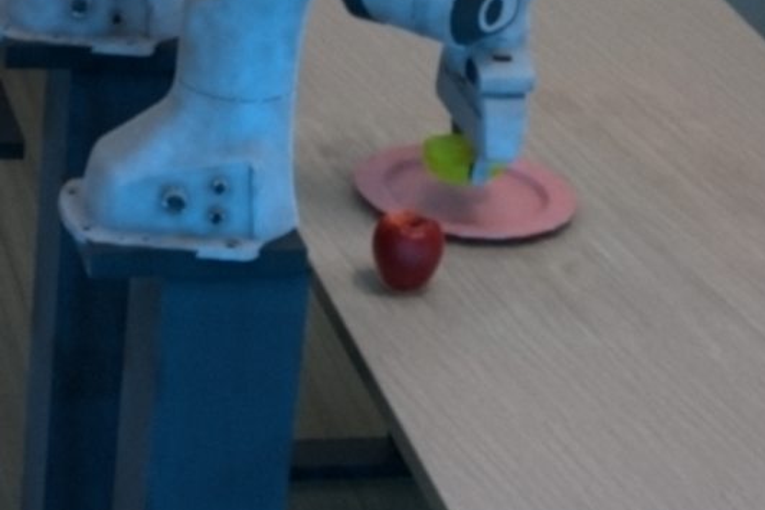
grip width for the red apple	0.07 metres
